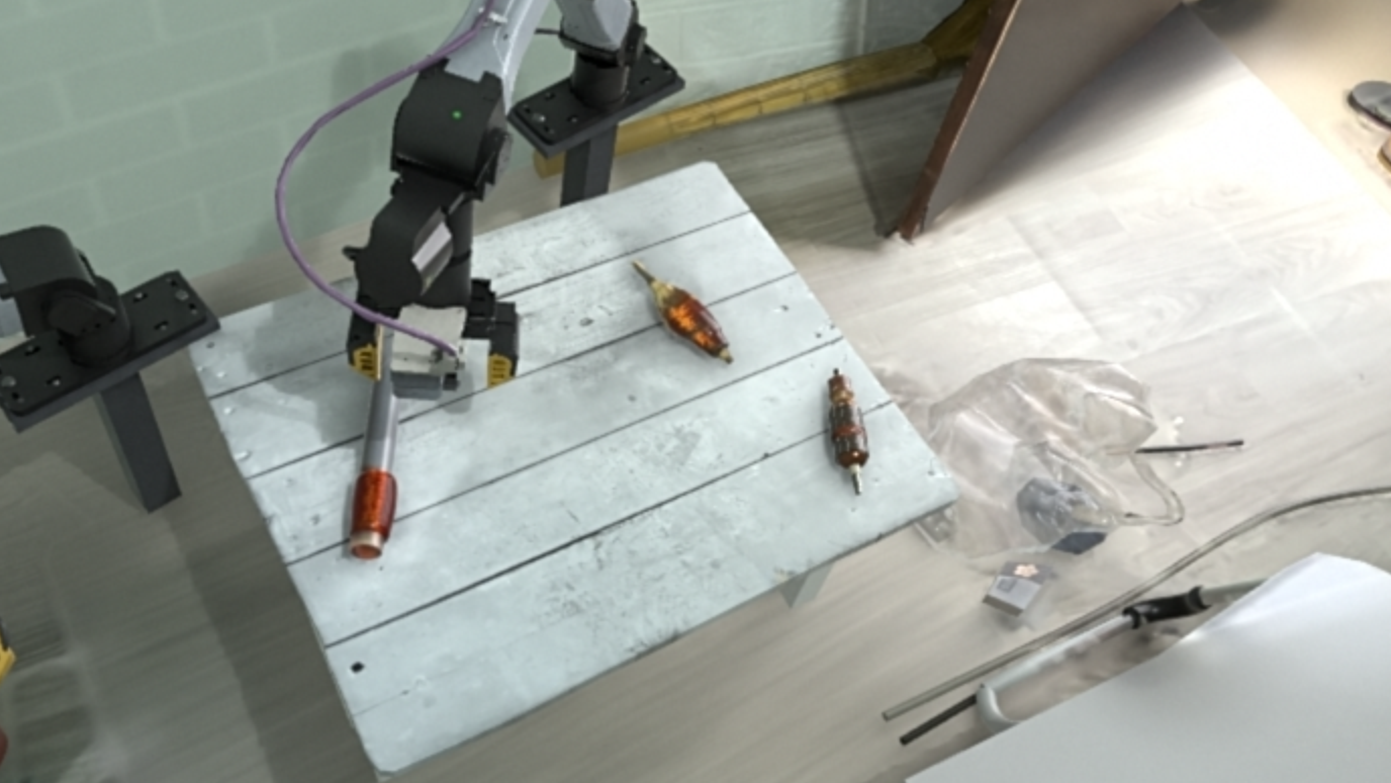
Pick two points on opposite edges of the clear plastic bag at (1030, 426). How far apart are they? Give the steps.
True size ≈ 24.0 cm
Endpoints: (1017, 360), (1055, 542)
Size in pixels = sqrt((1055 - 1017)^2 + (542 - 360)^2) = 186 px
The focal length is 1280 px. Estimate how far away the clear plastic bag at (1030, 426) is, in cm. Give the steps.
Distance from the camera = focal length * true size / size in pixels = 1280 * 24.0 / 186 = 165.2 cm
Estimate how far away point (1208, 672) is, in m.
1.26
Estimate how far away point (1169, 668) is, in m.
1.26
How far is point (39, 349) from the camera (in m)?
1.21
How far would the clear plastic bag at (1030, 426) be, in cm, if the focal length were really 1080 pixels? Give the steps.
Distance from the camera = focal length * true size / size in pixels = 1080 * 24.0 / 186 = 139.4 cm
